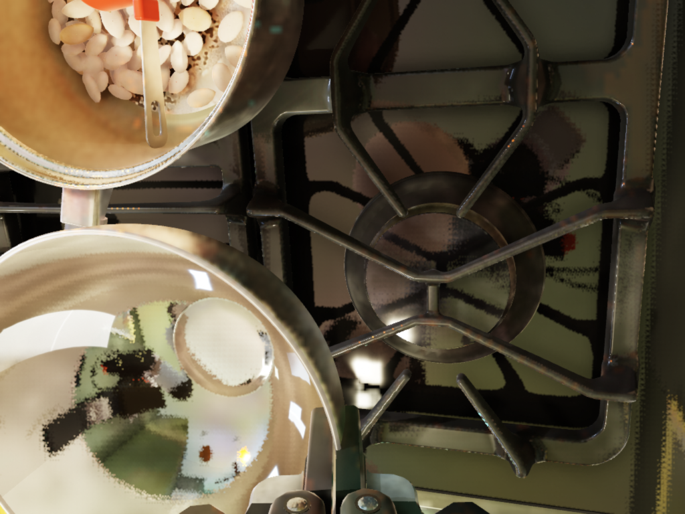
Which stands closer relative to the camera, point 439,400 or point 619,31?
point 619,31

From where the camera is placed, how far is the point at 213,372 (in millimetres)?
220

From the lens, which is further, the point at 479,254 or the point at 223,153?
the point at 223,153

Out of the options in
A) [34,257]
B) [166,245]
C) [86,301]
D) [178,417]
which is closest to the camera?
[166,245]

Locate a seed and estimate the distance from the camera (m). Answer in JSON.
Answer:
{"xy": [194, 98], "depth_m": 0.323}

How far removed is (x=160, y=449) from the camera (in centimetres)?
22.0

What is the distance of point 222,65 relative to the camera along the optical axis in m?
0.314

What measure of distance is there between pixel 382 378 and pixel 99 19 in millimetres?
285

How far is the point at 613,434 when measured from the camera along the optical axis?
0.347m

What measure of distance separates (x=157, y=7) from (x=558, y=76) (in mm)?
206

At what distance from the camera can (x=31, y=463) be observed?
19.7cm

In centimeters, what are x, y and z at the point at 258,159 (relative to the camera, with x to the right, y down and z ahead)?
(-5.2, -6.0, 36.1)

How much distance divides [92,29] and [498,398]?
0.335 meters

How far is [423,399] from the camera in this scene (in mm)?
406

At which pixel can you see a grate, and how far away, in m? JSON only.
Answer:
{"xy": [617, 387], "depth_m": 0.318}

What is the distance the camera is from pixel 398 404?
0.412m

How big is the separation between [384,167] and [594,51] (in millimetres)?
134

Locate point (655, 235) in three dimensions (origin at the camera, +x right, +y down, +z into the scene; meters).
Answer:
(0.181, -0.012, 0.337)

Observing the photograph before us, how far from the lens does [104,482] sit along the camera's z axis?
0.209 m
